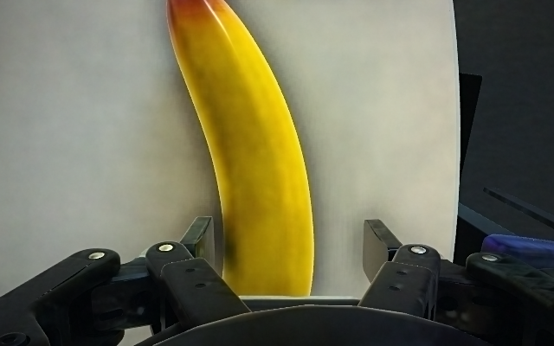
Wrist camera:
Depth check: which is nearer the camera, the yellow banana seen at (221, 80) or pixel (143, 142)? yellow banana seen at (221, 80)
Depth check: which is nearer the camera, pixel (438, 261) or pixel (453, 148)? pixel (438, 261)
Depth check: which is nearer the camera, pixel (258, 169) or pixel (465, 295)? pixel (465, 295)
